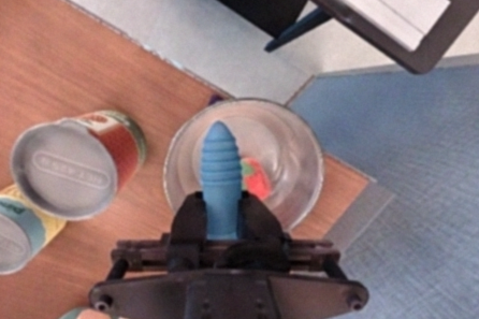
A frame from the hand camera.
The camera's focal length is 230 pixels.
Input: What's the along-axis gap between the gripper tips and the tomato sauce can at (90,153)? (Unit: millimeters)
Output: ~14 millimeters
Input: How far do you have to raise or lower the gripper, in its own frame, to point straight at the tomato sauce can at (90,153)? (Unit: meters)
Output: up: 0.033 meters
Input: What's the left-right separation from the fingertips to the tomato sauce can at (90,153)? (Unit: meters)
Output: left: 0.084 meters
